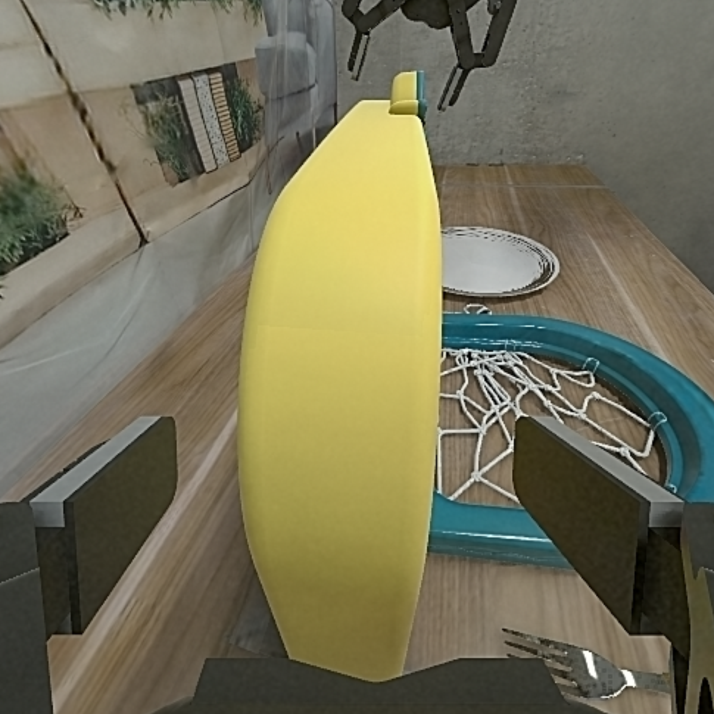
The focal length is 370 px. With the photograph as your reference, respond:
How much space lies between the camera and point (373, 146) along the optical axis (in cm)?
16.5

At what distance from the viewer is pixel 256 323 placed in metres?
0.105

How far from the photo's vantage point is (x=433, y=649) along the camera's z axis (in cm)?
27.0

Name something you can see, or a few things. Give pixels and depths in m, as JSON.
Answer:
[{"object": "round plate", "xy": [529, 262], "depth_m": 0.637}, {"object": "toy basketball hoop", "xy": [311, 330], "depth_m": 0.103}, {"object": "red-handled fork", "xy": [605, 683], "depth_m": 0.259}]

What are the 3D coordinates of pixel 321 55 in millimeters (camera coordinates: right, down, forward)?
(-103, -841, 889)

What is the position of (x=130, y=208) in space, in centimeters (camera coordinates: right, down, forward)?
(-29.0, -19.5, 42.0)

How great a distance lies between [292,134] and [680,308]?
2.693 feet

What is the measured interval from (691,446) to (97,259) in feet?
1.995

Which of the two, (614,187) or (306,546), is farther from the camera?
(614,187)

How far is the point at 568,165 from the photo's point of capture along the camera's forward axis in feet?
3.571

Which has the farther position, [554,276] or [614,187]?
[614,187]

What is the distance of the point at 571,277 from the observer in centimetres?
60.4

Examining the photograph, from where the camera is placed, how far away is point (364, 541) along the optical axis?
0.119 meters

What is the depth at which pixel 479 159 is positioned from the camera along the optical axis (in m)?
1.133

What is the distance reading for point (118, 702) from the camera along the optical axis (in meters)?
0.247

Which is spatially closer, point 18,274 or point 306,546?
point 306,546

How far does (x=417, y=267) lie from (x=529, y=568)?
0.921 feet

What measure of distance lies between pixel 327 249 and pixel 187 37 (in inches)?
21.51
